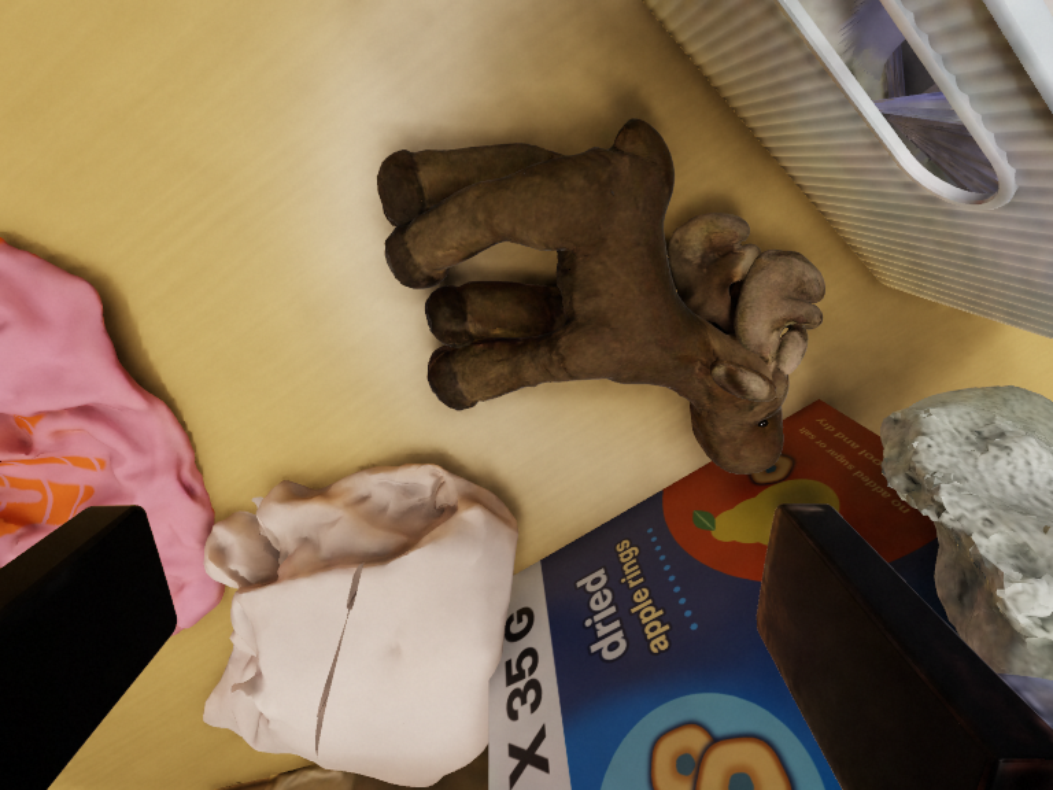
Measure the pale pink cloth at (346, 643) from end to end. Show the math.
Actual size ~ 17.6 cm
Opposite edges: (329, 769), (372, 467)
Size in pixels = sqrt((372 - 329)**2 + (769 - 467)**2) = 305 px
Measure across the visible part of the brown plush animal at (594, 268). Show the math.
Actual size ~ 11.0 cm
Opposite edges: (569, 381), (628, 120)
Size in pixels = sqrt((628 - 569)**2 + (381 - 120)**2) = 268 px
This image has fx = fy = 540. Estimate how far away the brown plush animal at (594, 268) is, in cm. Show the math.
Depth = focal length * actual size / size in pixels = 540 * 11.0 / 268 = 22.2 cm
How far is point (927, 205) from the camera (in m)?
0.189
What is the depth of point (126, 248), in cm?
26.0
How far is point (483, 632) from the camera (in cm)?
28.2
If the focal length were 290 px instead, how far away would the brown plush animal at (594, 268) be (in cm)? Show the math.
Depth = focal length * actual size / size in pixels = 290 * 11.0 / 268 = 11.9 cm
